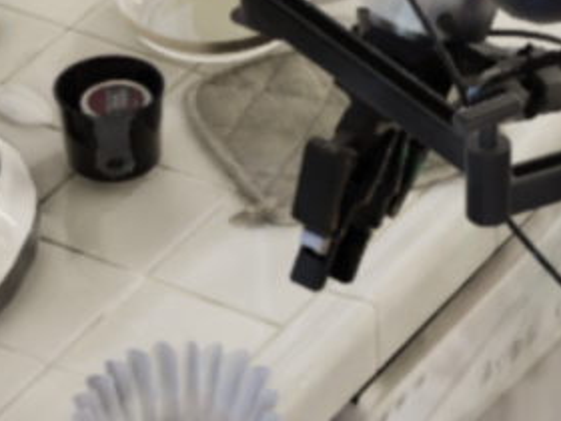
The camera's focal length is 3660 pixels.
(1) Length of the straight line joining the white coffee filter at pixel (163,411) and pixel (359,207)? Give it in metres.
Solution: 0.18 m
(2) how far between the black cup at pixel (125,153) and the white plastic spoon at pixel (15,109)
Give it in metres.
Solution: About 0.16 m, straight-line.
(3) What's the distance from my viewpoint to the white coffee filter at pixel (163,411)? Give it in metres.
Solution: Depth: 2.32 m.
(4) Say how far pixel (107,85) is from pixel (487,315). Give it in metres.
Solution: The distance is about 0.31 m.
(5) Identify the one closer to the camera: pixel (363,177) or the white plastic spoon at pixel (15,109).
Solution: Pretty sure it's pixel (363,177).
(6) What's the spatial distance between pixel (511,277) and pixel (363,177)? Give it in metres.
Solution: roughly 0.36 m
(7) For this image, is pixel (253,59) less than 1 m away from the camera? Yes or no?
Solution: no
